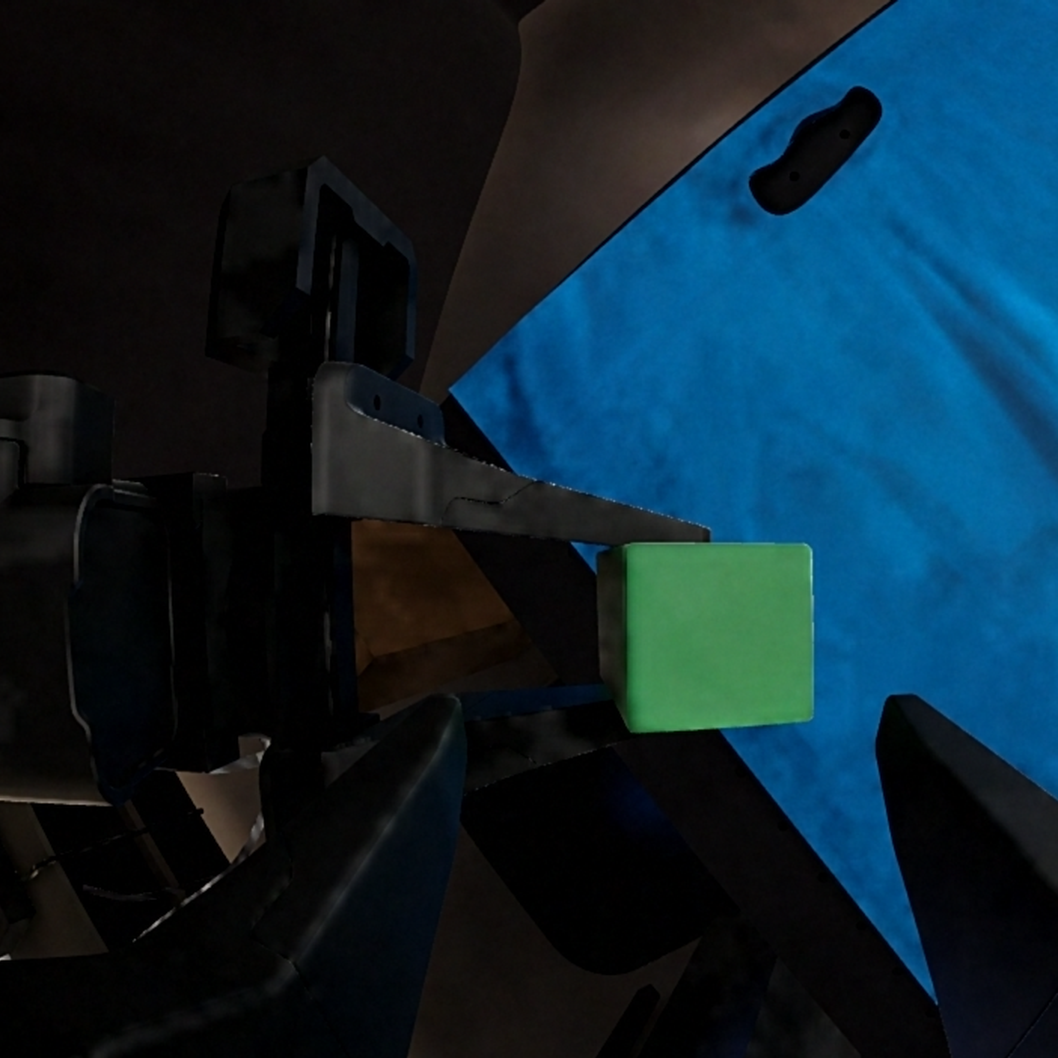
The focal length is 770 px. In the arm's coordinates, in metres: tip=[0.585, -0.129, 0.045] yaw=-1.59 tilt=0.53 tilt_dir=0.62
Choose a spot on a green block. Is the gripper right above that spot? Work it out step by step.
Green block: pixel (740, 611)
Going straight down, the gripper lands at: (691, 713)
Gap right in the picture ≈ 0.007 m
Gap up in the picture ≈ 0.015 m
Picture right, in the arm's axes = (cos(yaw), sin(yaw)) = (cos(-1.59), sin(-1.59)) = (-0.019, -1.000)
Picture up, in the arm's axes = (-sin(yaw), cos(yaw)) = (1.000, -0.019)
Move = gap right × picture right + gap up × picture up = 0.007 × (-0.019, -1.000) + 0.015 × (1.000, -0.019) = (0.015, -0.007) m
Target = tip + move = (0.585, -0.129) + (0.015, -0.007) = (0.600, -0.136) m
Distance to move = √(0.015² + (-0.007)²) = 0.017 m
Lined up (within 0.02 m)? 0.017 < 0.02, so yes
